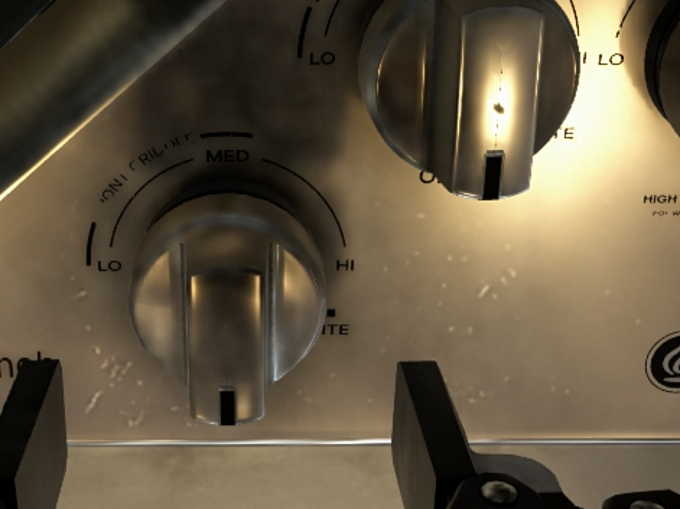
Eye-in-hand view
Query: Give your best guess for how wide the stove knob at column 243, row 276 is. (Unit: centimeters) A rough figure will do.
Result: About 4 centimeters
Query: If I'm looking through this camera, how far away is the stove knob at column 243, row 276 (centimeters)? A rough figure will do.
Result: About 21 centimeters
